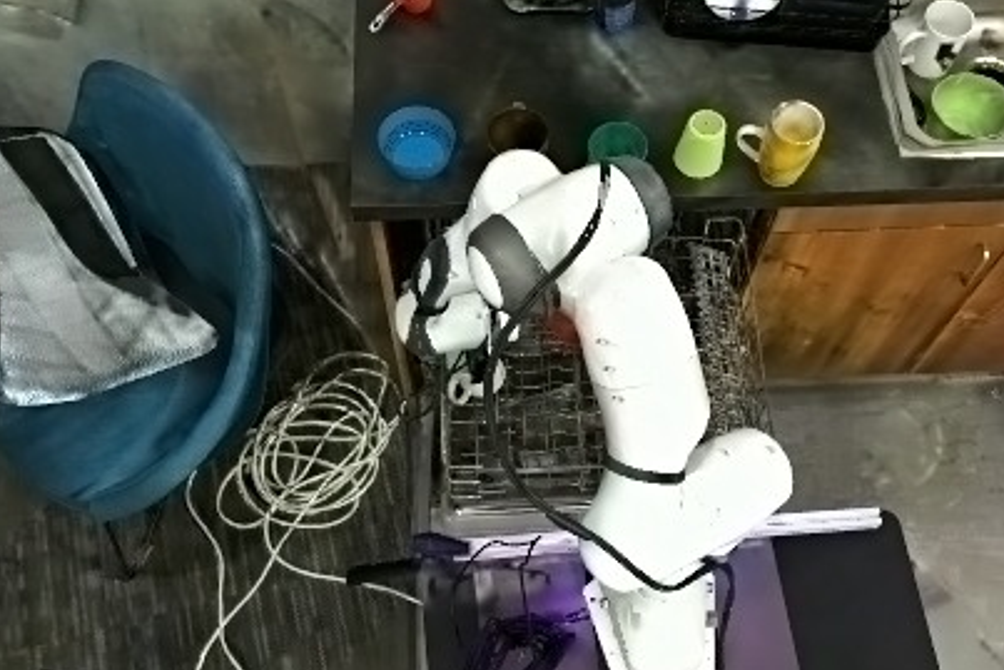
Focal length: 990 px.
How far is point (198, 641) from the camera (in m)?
2.151
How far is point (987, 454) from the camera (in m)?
2.342
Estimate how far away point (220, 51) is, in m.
2.254
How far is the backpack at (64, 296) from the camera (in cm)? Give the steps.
Physical size: about 48.9 cm
Endpoints: (17, 127), (93, 395)
Size in pixels = sqrt((93 - 17)^2 + (395 - 127)^2) = 279 px
Distance from the camera = focal length * physical size / size in pixels = 990 * 48.9 / 279 = 173.5 cm
